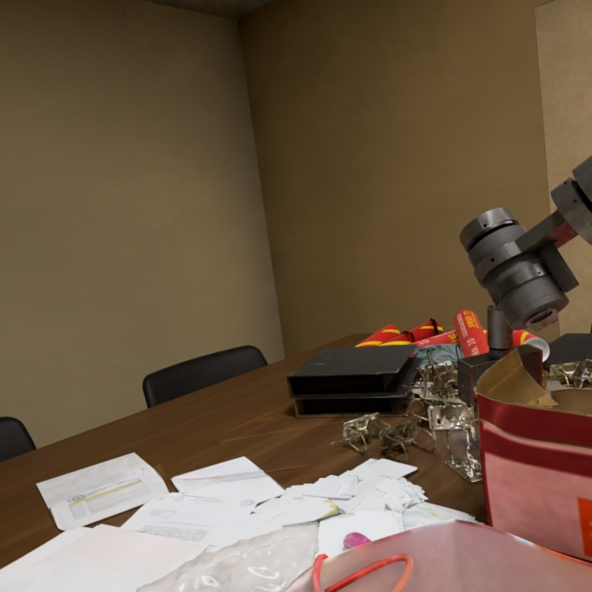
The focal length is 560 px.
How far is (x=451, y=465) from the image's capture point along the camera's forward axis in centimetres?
105.1

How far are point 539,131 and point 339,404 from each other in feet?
6.262

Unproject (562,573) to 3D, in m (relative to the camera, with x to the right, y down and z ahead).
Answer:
(0.137, 0.142, 0.287)

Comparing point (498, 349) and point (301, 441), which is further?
point (301, 441)

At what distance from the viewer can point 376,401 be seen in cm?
137.7

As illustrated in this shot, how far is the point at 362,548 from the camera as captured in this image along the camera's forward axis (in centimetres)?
31.6

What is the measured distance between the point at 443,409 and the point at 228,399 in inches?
27.40

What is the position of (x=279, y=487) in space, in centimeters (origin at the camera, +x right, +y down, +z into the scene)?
(-3.2, 36.2, 105.5)

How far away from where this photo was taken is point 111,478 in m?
1.204

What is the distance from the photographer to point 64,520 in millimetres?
1040

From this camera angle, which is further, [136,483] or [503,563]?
[136,483]

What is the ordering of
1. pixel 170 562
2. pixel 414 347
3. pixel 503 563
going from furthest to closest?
pixel 414 347 → pixel 170 562 → pixel 503 563

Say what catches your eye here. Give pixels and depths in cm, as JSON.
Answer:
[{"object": "printed form", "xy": [128, 480], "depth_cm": 118.0}, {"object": "black binder", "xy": [336, 372], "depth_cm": 140.5}, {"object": "metal clip", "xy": [451, 416], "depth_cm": 121.2}]

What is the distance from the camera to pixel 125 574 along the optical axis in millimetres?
824

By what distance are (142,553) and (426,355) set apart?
101.0 centimetres

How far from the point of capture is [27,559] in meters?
0.895

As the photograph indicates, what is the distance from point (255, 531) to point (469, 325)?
3.410 feet

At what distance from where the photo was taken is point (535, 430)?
2.413ft
